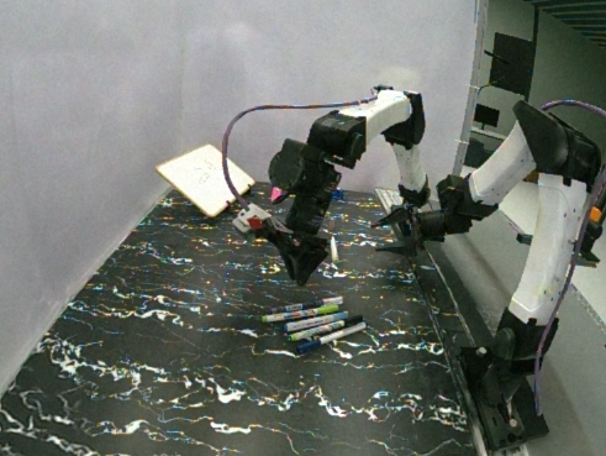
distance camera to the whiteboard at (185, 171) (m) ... 0.85
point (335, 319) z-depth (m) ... 0.55
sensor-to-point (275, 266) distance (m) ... 0.68
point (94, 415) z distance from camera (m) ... 0.31
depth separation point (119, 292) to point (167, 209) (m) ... 0.33
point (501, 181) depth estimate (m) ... 0.45
